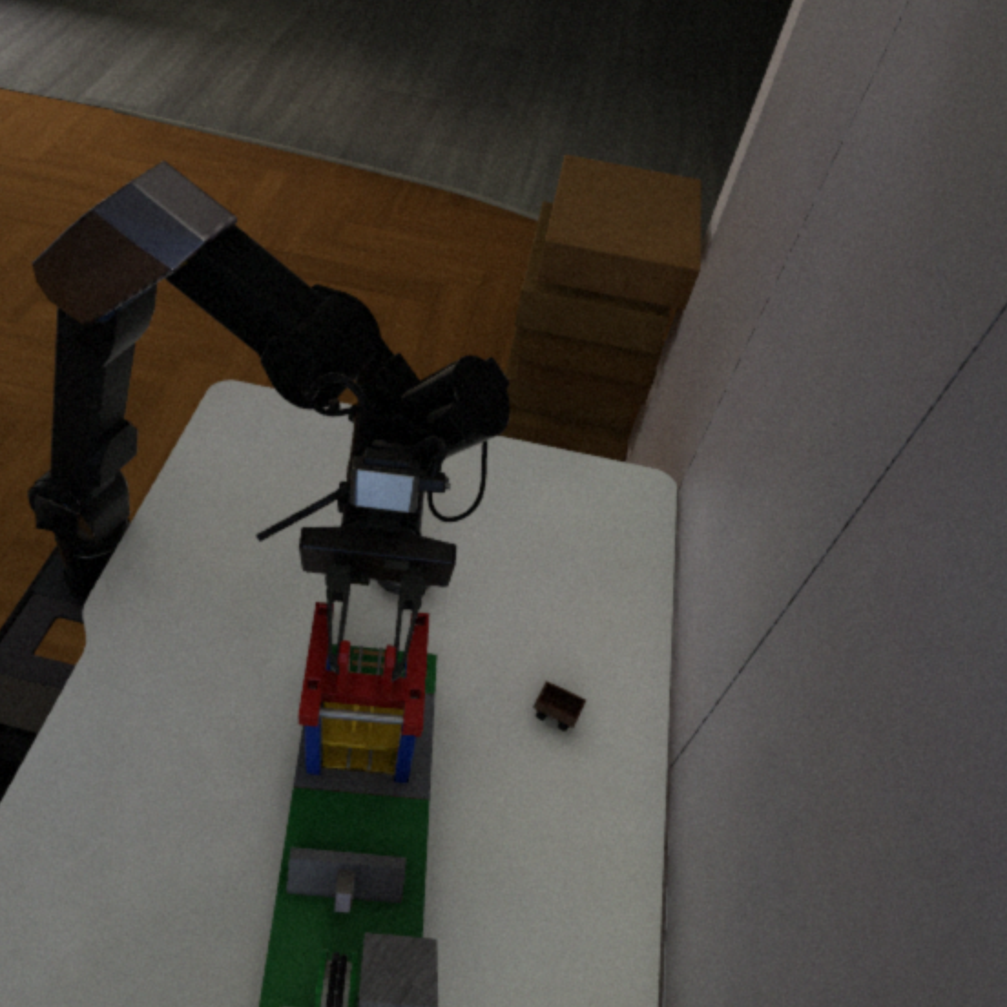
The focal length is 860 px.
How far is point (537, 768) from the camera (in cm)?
79.7
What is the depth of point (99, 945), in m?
0.67
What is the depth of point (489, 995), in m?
0.68
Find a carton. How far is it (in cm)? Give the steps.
Position in the image: (654, 230)
Edges: (550, 216), (700, 246)
Size in pixels = sqrt((700 - 550)^2 + (246 - 216)^2) = 153 px
Actual size ≈ 29.8 cm
Distance from the camera = focal length * actual size / size in pixels = 860 * 29.8 / 153 = 167.5 cm
